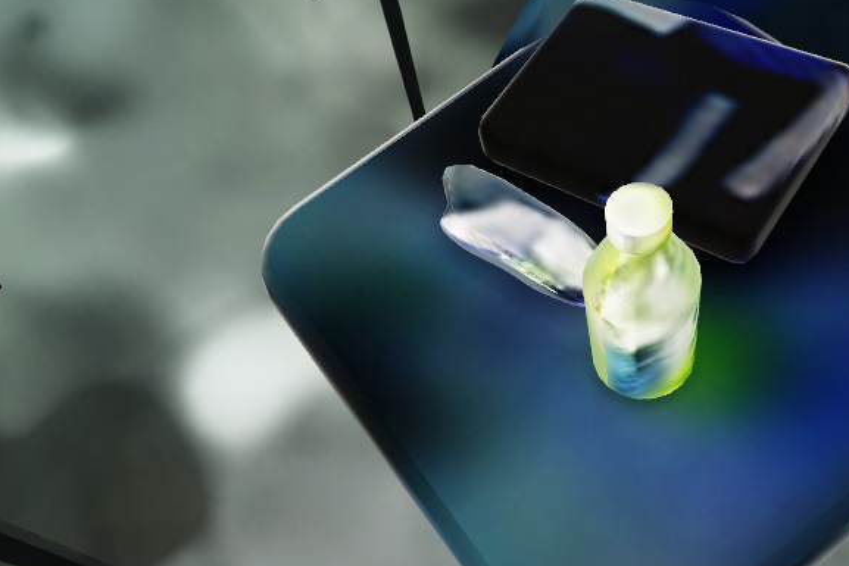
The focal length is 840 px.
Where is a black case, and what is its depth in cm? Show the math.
Location: (762, 108)
Edge pixels: (532, 55), (809, 171)
Size in the image = √((809 - 532)² + (171 - 55)²) = 300 px
Physical size ≈ 21.7 cm
Depth = focal length · physical size / size in the image = 840 · 21.7 / 300 = 60.8 cm
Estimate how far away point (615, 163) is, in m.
0.568
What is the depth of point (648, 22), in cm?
62.1
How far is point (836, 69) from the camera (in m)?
0.564
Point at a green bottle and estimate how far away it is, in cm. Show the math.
Location: (637, 306)
Edge pixels: (587, 318), (698, 313)
Size in the image = √((698 - 587)² + (318 - 313)²) = 111 px
Physical size ≈ 6.1 cm
Depth = focal length · physical size / size in the image = 840 · 6.1 / 111 = 46.2 cm
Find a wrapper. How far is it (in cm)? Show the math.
Location: (505, 243)
Edge pixels: (498, 266), (537, 200)
Size in the image = √((537 - 498)² + (266 - 200)²) = 77 px
Physical size ≈ 5.3 cm
Depth = focal length · physical size / size in the image = 840 · 5.3 / 77 = 57.8 cm
